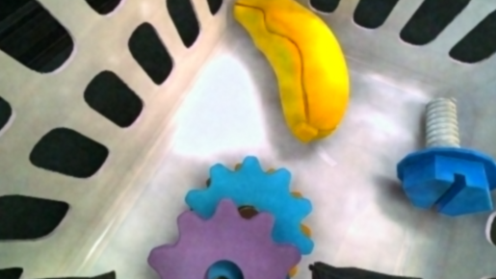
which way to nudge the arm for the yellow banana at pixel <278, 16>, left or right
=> I'd say right.
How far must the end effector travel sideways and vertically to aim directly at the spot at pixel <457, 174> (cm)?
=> The offset is 8.8 centimetres right and 3.4 centimetres up.
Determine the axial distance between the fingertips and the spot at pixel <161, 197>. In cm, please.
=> Approx. 3.2 centimetres.
